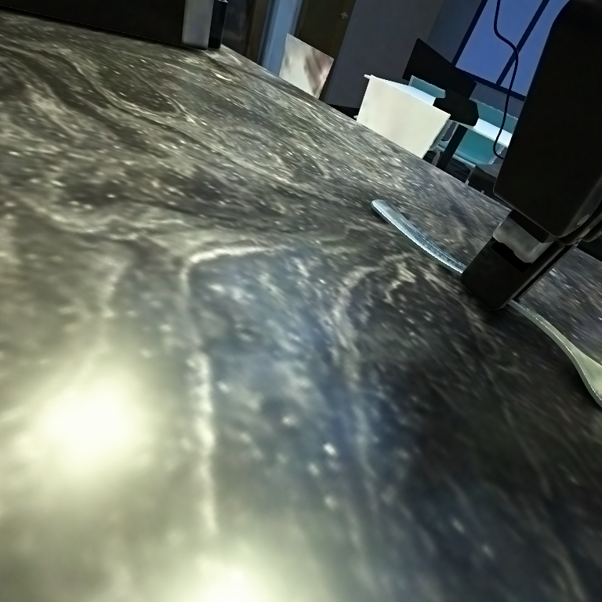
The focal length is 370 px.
The surface at (197, 433) is at a depth of 0.08 m.
The surface at (178, 365) sits 0.09 m from the camera.
The distance separating the surface at (206, 358) and the surface at (53, 98) is roughly 0.18 m.
Going straight from the surface at (197, 433) to the surface at (560, 157) covers 0.11 m.
Between the surface at (53, 98) and the surface at (560, 157), the lens is nearest to the surface at (560, 157).
Between the surface at (304, 308) and the surface at (178, 365), the distance is 0.05 m.
